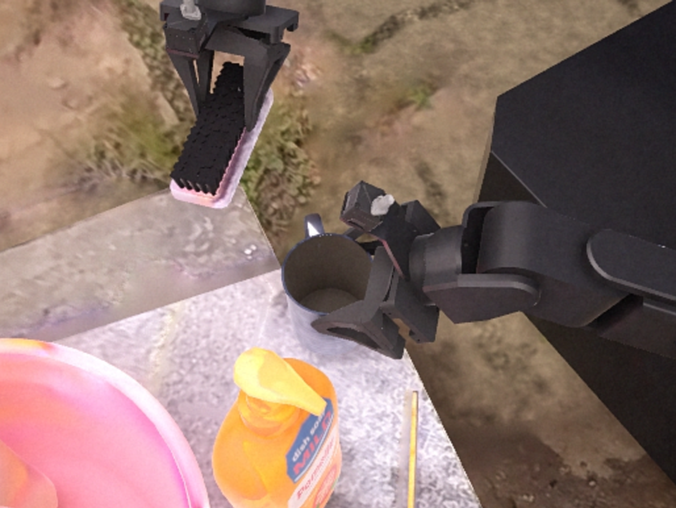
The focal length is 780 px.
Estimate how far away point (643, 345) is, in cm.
61.3
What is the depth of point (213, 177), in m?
0.657
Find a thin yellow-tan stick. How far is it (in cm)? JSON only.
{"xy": [414, 419], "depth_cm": 71.0}
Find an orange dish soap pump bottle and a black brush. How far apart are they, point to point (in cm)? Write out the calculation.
Orange dish soap pump bottle: pixel (291, 466), depth ≈ 50.7 cm
Black brush: pixel (201, 162), depth ≈ 66.5 cm
Difference across the image ≈ 24.4 cm
Depth difference = 66.5 − 50.7 = 15.8 cm
Straight-line distance = √(difference across the image² + depth difference²) = √(24.4² + 15.8²) = 29.1 cm
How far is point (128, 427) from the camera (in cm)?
61.7
